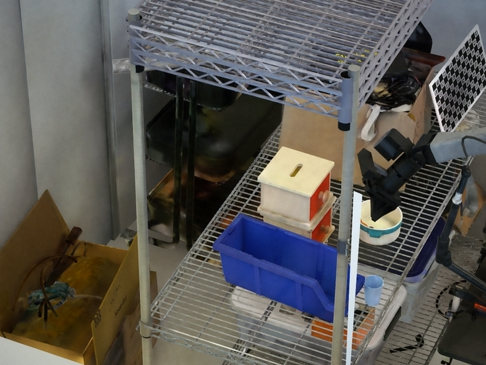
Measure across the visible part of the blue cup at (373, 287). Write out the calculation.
Real size ≈ 7.7 cm
Edge pixels: (373, 275), (373, 305)
Apparent size = 305 - 275 = 30 px
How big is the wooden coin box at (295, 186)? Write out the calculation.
Real size ≈ 19.4 cm
Edge pixels: (259, 175), (331, 198)
Apparent size = √((331 - 259)² + (198 - 175)²) = 76 px
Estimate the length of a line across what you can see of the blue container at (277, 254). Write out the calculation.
Real size ≈ 17.5 cm
Edge pixels: (267, 297), (292, 231)
Apparent size = √((292 - 267)² + (297 - 231)²) = 71 px
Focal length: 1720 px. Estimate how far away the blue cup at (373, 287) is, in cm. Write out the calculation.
Depth = focal length × real size / apparent size = 1720 × 7.7 / 30 = 441.5 cm
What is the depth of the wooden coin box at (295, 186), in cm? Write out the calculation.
Depth = focal length × real size / apparent size = 1720 × 19.4 / 76 = 439.1 cm
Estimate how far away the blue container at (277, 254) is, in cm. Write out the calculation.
Depth = focal length × real size / apparent size = 1720 × 17.5 / 71 = 423.9 cm
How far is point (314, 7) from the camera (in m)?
3.796
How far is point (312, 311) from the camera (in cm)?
425.6
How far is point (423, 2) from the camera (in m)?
3.852
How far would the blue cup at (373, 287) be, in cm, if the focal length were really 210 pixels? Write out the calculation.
Depth = focal length × real size / apparent size = 210 × 7.7 / 30 = 53.9 cm
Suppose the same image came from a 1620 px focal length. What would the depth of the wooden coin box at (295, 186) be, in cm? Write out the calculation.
Depth = focal length × real size / apparent size = 1620 × 19.4 / 76 = 413.5 cm
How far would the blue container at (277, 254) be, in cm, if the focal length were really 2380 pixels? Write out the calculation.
Depth = focal length × real size / apparent size = 2380 × 17.5 / 71 = 586.6 cm
